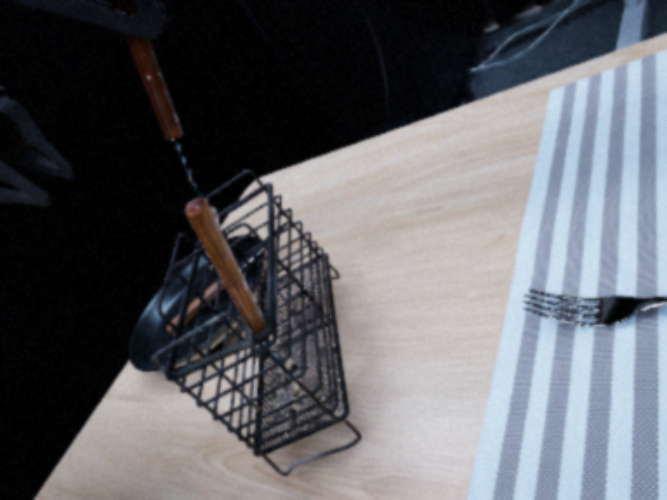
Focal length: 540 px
Point (405,49) and the black wire utensil basket at pixel (332,323): which one is nearer to the camera? Use a full sentence.
Looking at point (405,49) and the black wire utensil basket at pixel (332,323), what sits nearer the lens is the black wire utensil basket at pixel (332,323).

Find the distance between point (19,179) and the camera. Use a full sentence.
Looking through the camera, point (19,179) is about 451 mm away.

Work out which of point (386,144) and point (214,443) is closer to the camera. Use a full sentence.
Checking point (386,144) against point (214,443), the one with less depth is point (214,443).

Camera distance of point (134,146)? Use a full sentence.
The camera sees point (134,146) at a depth of 1615 mm.

Find the real distance, not the image one, between point (256,200) and point (565,457). Use a full sentence.
Between point (256,200) and point (565,457), the distance is 620 mm.

Find the real distance, not the image one, between point (405,49) and the black wire utensil basket at pixel (332,323). Use a full sentence.
A string stretched from point (405,49) to the black wire utensil basket at pixel (332,323) would measure 1509 mm.

From the camera's point of view, which is nearer: point (256,200) or point (565,457)? Use a full sentence.
Between point (565,457) and point (256,200), the nearer to the camera turns out to be point (565,457).

